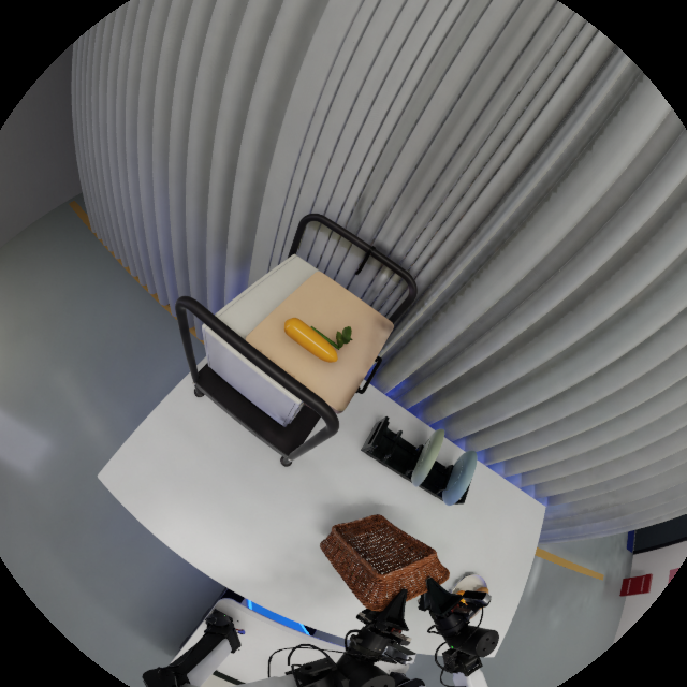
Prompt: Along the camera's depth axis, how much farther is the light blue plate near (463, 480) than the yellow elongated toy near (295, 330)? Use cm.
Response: 17.1

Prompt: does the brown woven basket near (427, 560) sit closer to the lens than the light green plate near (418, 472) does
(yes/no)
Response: Yes.

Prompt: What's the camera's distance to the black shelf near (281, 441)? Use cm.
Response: 65.1

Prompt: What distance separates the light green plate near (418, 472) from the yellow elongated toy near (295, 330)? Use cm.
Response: 52.1

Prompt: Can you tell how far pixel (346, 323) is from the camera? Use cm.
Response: 61.1

